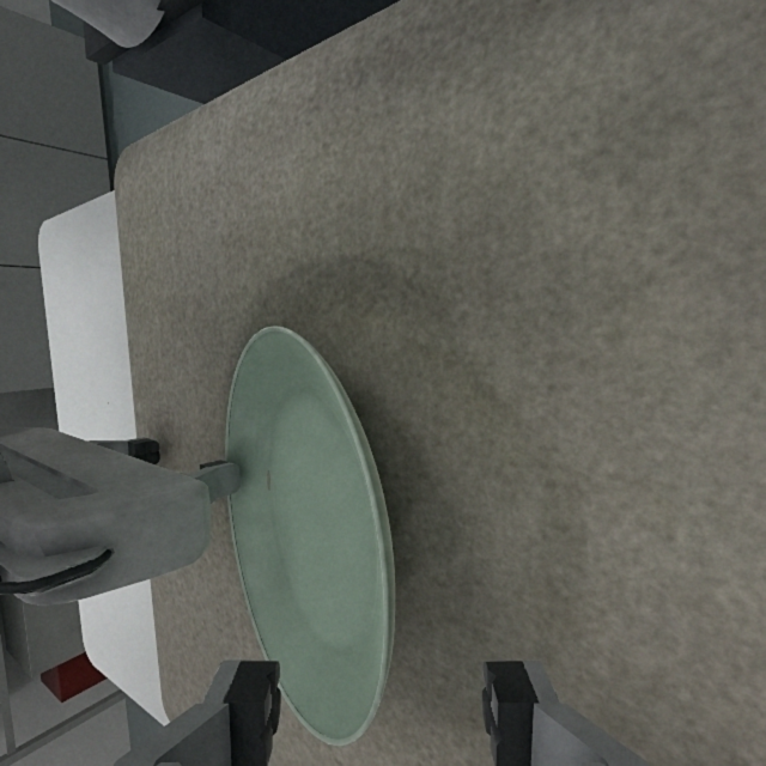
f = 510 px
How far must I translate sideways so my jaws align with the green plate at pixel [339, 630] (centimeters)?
Probably 1.9 centimeters to the left.
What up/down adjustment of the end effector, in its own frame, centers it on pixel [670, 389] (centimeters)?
It's 7.4 centimeters up.
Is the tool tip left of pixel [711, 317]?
yep
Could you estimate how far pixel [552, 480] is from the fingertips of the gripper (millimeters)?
93 millimeters in a straight line.
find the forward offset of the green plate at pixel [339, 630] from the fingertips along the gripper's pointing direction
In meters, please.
Around 0.087 meters to go.
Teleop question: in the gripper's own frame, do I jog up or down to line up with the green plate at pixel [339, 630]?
You'd move down.
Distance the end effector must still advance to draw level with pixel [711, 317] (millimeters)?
Roughly 29 millimeters ahead of the tips.
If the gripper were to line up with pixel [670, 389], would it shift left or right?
Looks like right.
